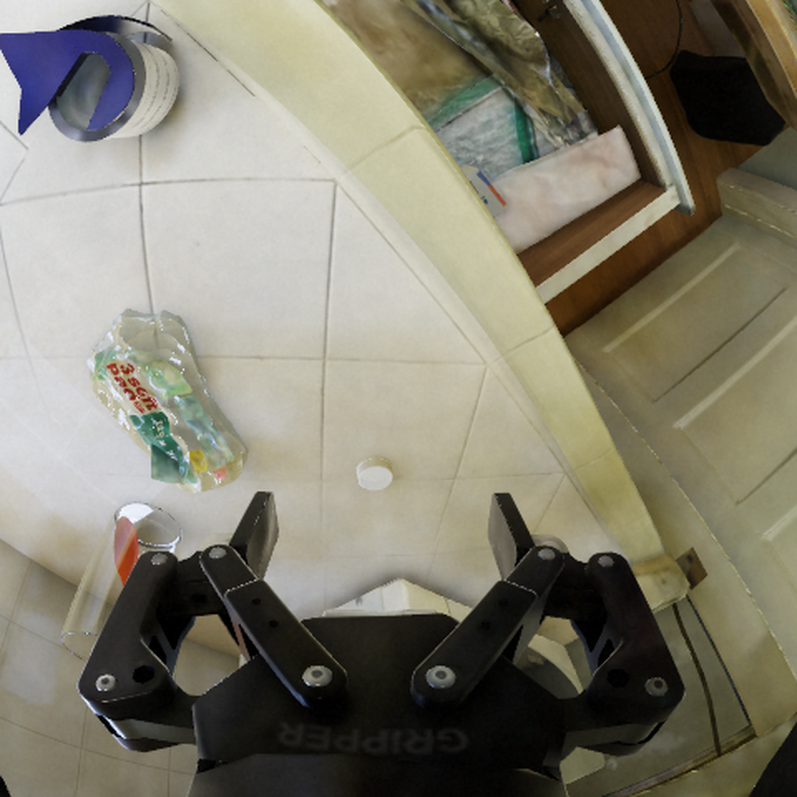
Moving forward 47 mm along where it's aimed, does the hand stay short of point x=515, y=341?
Yep.
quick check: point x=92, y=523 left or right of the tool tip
Left.
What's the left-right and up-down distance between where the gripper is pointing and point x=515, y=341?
Right by 86 mm, then up by 45 mm.
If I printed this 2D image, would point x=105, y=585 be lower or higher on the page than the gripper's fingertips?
Lower.
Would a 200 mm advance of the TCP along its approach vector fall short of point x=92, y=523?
Nope.
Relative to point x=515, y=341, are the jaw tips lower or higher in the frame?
Lower.
